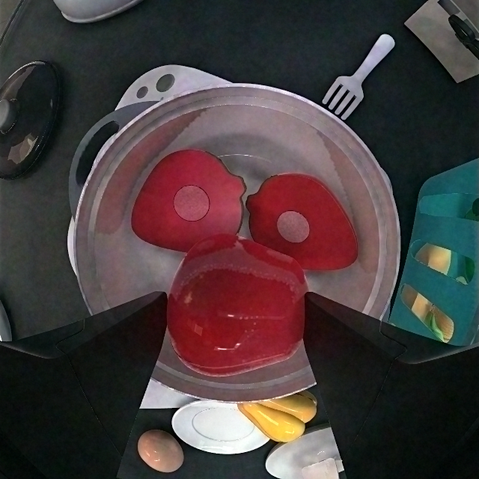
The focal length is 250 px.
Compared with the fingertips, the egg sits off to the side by 77 mm to the left.
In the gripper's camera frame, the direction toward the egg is down.
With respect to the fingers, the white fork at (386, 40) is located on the right.
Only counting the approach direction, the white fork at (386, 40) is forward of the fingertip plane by 84 mm.
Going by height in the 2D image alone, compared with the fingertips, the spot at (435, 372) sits lower.
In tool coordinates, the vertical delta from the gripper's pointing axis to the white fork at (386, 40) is 168 mm up.
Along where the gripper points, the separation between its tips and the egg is 41 mm.
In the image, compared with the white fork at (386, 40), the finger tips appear lower.
